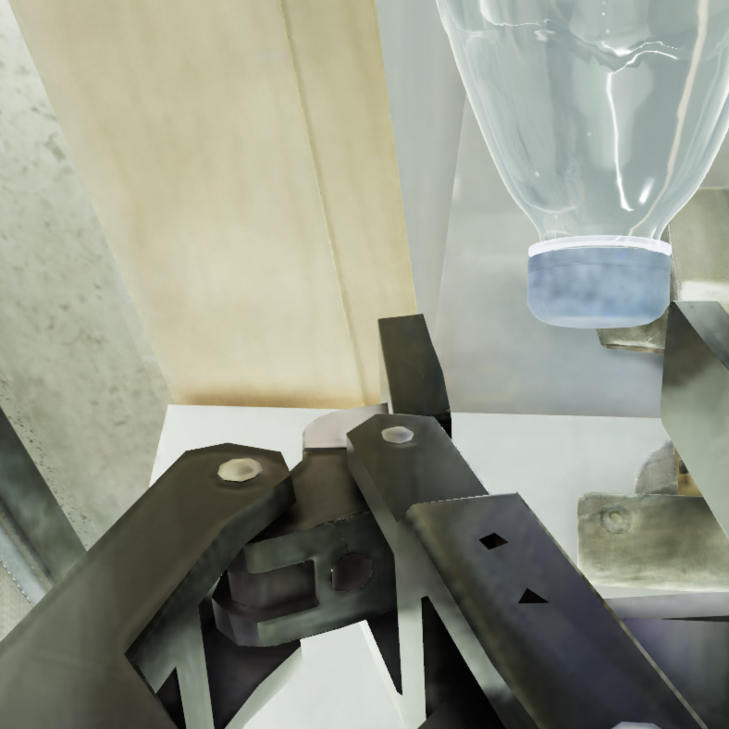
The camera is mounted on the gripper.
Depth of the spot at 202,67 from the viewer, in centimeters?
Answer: ~19.8 centimeters
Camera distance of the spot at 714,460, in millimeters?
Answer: ~148 millimeters
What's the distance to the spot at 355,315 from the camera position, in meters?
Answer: ~0.242 meters
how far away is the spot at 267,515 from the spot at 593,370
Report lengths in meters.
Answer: ~0.173 meters
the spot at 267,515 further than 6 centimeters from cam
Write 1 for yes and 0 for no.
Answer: 1
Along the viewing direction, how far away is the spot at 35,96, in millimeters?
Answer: ~559 millimeters
